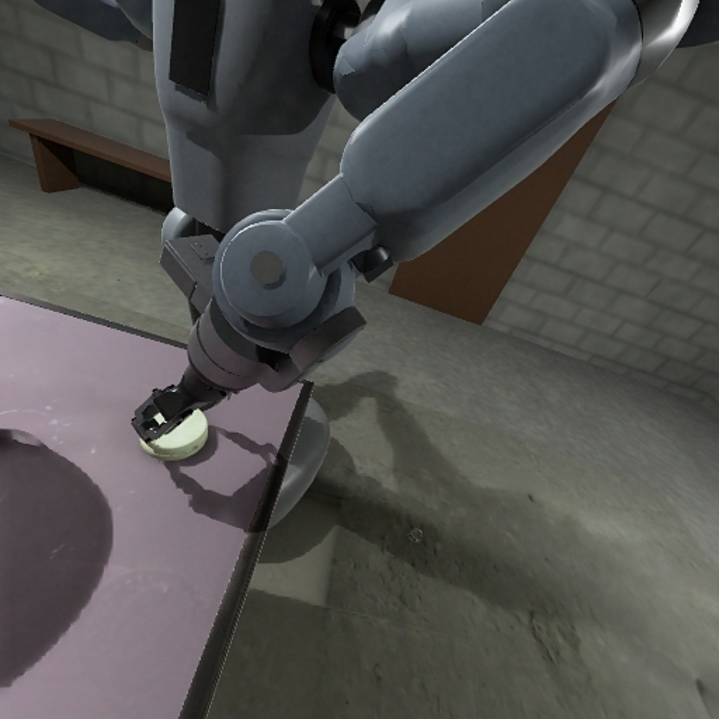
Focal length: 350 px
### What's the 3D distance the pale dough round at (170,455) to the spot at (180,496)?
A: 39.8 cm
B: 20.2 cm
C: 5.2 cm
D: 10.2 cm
C

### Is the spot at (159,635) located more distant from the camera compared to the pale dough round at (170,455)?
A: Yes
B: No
B

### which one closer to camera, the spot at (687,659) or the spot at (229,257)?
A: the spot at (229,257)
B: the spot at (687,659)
A

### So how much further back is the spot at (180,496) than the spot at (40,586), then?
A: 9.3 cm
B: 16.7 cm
A

